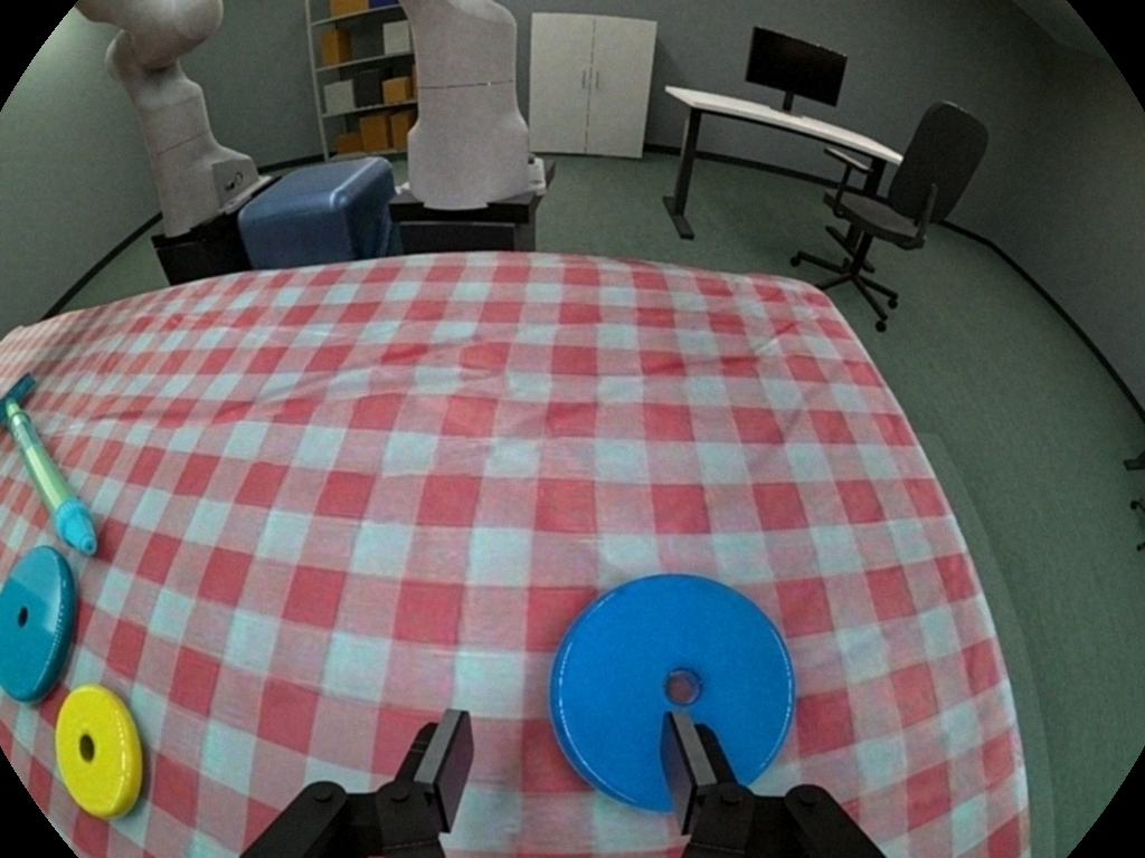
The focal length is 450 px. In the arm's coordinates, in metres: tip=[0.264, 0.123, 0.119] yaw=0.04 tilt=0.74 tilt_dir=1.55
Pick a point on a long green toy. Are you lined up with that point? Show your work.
Long green toy: at (82, 528)
Spot straight below the gripper: (563, 741)
Offset right in the image ≈ -0.306 m
Offset up in the image ≈ 0.052 m
Image right, in the arm's axes = (cos(yaw), sin(yaw)) = (cos(0.04), sin(0.04)) = (0.999, 0.040)
Image up, in the arm's axes = (-sin(yaw), cos(yaw)) = (-0.040, 0.999)
Move = offset right × image right + offset up × image up = -0.306 × (0.999, 0.040) + 0.052 × (-0.040, 0.999) = (-0.308, 0.040) m
Target = tip + move = (0.264, 0.123) + (-0.308, 0.040) = (-0.044, 0.163) m
Length of the move = √((-0.308)² + 0.040²) = 0.311 m
Lined up (within 0.02 m)? 0.311 ≥ 0.02, so no
